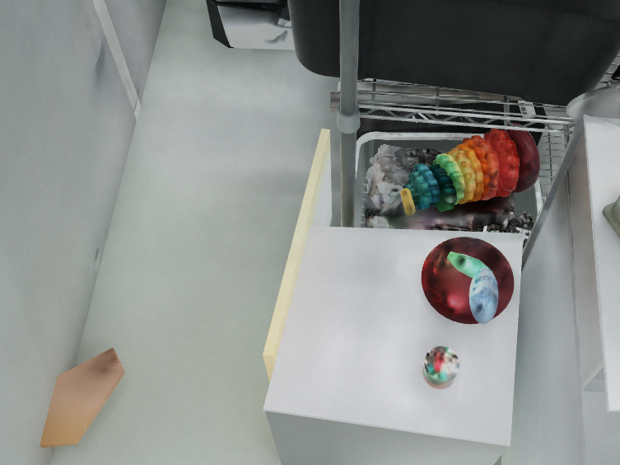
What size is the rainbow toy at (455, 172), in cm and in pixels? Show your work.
Physical size ≈ 28.9 cm
Edges: (404, 184), (539, 153)
Size in the image = √((539 - 404)² + (184 - 153)²) = 139 px
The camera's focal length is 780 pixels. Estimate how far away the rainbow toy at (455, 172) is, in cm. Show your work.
Distance = focal length · physical size / size in the image = 780 · 28.9 / 139 = 162.2 cm
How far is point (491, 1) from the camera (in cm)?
100.6
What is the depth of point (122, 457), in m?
1.592
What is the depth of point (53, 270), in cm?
154.0
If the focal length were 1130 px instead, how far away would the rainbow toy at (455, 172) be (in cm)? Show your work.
Distance = focal length · physical size / size in the image = 1130 · 28.9 / 139 = 234.9 cm
